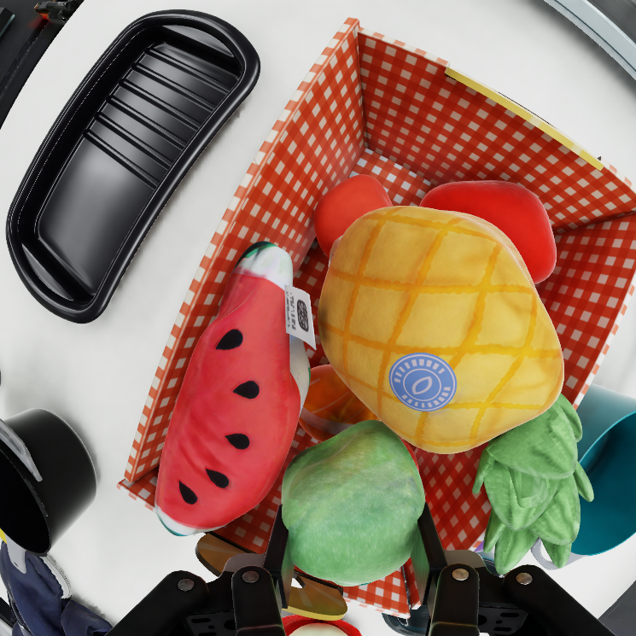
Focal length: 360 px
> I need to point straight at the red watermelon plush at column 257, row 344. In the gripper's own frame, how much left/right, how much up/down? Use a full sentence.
To line the gripper up with the red watermelon plush at column 257, row 344 in its own frame, it should move 1.4 inches to the left and 2.7 inches up.
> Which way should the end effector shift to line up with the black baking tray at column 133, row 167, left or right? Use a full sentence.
The black baking tray at column 133, row 167 lies to the gripper's left.
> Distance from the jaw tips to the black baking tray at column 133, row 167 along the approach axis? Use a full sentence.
Measured along the approach axis, the fingertips are short of the black baking tray at column 133, row 167 by 4.9 inches.
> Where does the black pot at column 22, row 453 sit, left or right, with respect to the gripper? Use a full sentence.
The black pot at column 22, row 453 lies to the gripper's left.
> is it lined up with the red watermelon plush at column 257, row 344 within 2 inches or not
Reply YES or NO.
NO
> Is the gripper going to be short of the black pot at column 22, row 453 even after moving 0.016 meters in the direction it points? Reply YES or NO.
YES
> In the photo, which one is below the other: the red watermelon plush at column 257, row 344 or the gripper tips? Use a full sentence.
In the photo, the gripper tips are below the red watermelon plush at column 257, row 344.
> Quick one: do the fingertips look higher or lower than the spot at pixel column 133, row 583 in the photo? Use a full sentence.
The fingertips are higher in the photo.
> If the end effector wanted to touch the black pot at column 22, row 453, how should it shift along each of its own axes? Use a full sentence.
In the end effector's own frame, reaching the black pot at column 22, row 453 takes a move of 9.1 inches to the left, 0.8 inches down and 1.5 inches forward.
